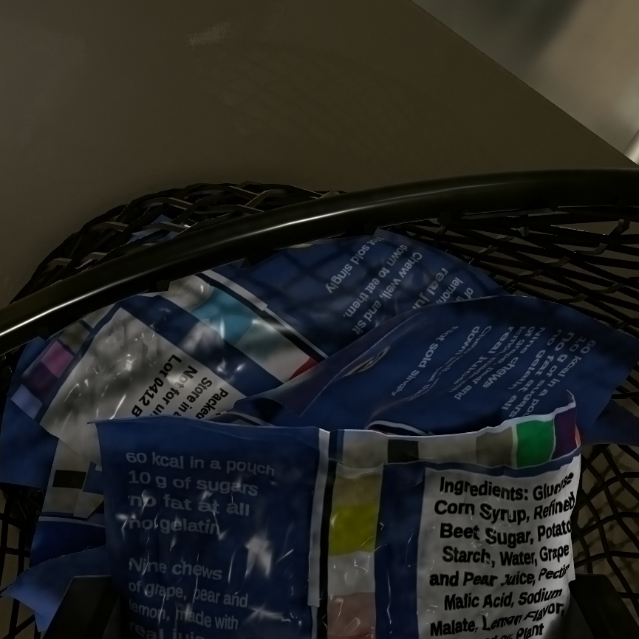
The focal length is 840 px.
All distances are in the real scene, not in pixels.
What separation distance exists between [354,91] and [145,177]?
0.144 feet

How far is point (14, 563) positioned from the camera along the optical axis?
186 mm

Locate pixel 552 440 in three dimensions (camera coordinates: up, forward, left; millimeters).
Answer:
(-15, 103, -28)

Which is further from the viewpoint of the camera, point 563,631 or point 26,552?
point 26,552

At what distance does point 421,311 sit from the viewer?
10.0 cm

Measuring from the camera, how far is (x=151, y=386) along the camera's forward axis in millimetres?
130

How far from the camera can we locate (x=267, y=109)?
0.161 metres

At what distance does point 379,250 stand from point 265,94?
43mm

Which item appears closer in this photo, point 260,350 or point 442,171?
point 260,350

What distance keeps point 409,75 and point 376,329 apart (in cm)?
7.9

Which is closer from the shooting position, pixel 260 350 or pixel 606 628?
pixel 606 628

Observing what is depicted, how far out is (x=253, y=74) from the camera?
6.24 inches

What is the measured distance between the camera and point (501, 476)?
10.5 cm

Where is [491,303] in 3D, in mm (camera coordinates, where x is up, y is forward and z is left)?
(2, 110, -22)

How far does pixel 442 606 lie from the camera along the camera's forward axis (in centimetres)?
10.7

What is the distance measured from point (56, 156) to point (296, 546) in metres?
0.090

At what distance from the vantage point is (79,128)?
156 mm
